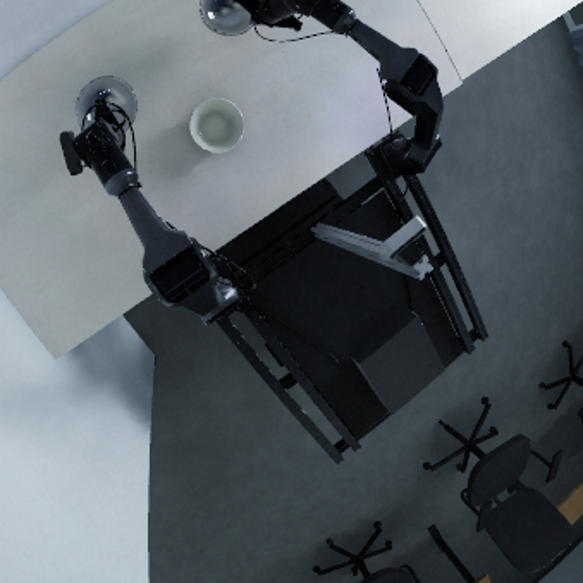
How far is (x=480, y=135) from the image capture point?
1.994m

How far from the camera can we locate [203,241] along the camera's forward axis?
0.995 metres

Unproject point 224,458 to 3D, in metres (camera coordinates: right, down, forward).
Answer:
(-0.355, 0.942, 2.112)

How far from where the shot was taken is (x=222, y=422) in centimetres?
203.6

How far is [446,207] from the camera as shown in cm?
204.8

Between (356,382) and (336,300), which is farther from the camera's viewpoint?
(356,382)

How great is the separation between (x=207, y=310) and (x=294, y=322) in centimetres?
53.9

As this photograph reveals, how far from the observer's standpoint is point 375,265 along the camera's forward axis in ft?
3.833

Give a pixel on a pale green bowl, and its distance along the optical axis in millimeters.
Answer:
[222,126], 919 millimeters

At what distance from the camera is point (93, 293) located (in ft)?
3.124

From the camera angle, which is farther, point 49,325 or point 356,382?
point 356,382

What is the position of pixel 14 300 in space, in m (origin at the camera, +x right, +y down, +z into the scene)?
(-0.727, 0.049, 0.894)

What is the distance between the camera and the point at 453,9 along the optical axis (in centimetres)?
99.5

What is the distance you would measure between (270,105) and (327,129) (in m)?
0.166

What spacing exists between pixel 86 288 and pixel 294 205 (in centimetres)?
93.2

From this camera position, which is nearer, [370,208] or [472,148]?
[370,208]

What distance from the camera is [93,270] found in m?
0.936

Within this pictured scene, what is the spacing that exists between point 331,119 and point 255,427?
65.01 inches
